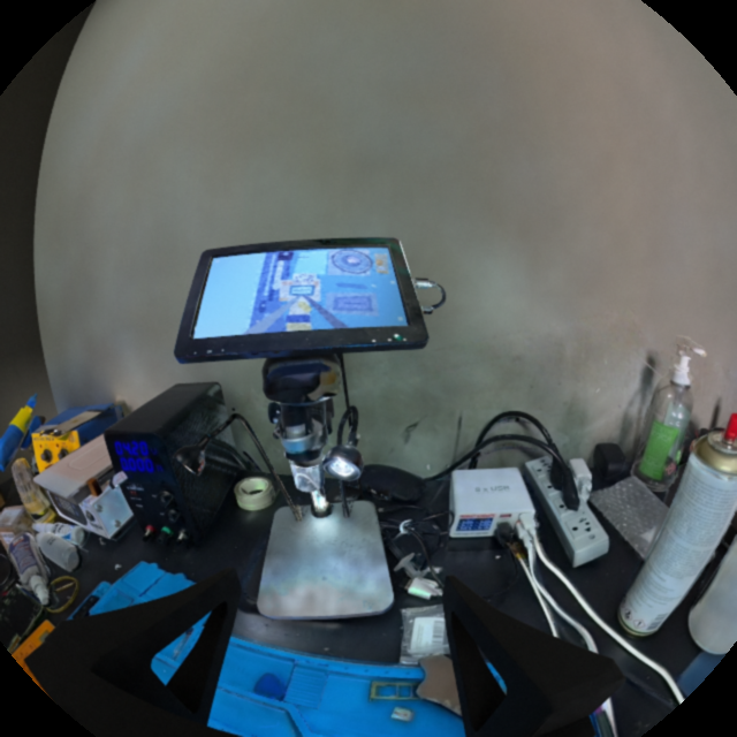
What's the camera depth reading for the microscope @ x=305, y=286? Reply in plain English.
The camera is separated from the microscope @ x=305, y=286 by 9.1 inches.
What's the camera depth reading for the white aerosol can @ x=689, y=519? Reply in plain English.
The camera is separated from the white aerosol can @ x=689, y=519 by 4.2 inches.
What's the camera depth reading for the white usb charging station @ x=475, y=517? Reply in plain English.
The camera is separated from the white usb charging station @ x=475, y=517 by 11.0 inches.
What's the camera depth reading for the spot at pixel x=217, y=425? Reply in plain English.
The camera is separated from the spot at pixel x=217, y=425 by 15.5 inches.
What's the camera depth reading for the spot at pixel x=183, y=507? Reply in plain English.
The camera is separated from the spot at pixel x=183, y=507 by 10.8 inches.
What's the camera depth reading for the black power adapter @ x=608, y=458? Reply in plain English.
The camera is separated from the black power adapter @ x=608, y=458 by 13.4 inches.
